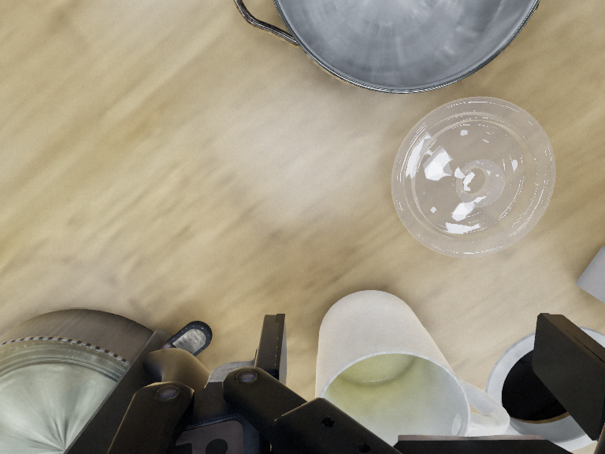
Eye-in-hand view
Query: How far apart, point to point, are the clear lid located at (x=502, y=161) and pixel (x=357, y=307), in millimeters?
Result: 116 mm
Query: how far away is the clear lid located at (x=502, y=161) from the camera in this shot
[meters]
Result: 0.253 m
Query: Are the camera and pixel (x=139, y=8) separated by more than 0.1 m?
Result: yes
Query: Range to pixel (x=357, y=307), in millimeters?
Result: 255 mm
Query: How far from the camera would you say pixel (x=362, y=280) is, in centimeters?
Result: 28.0 cm
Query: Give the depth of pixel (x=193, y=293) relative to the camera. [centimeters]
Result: 28.4 cm
